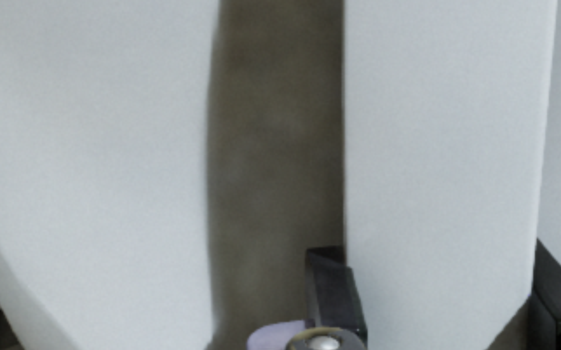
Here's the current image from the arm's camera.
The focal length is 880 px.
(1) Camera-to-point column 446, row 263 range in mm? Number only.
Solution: 149
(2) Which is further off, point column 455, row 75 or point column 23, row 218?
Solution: point column 23, row 218
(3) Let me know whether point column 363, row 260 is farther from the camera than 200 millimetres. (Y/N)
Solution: N.
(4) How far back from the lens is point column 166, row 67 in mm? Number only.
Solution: 193
